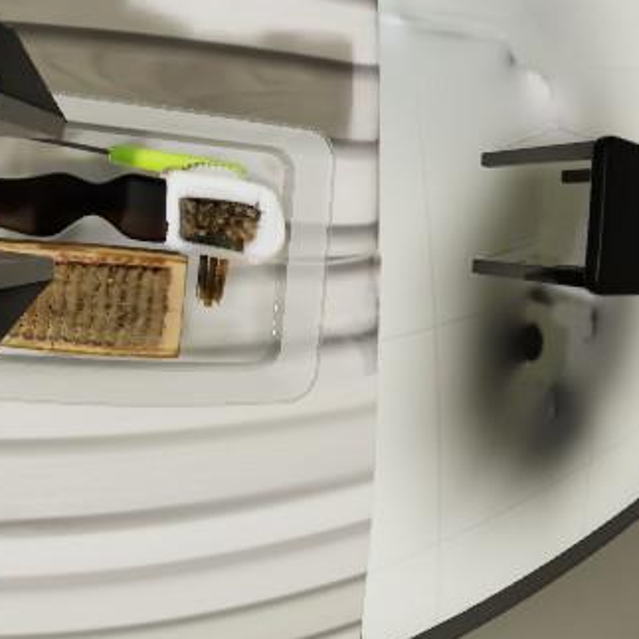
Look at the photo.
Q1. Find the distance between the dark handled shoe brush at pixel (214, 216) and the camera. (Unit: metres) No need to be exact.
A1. 0.24 meters

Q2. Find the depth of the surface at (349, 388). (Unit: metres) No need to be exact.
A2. 0.32 meters

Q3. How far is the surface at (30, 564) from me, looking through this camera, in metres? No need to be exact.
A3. 0.26 meters

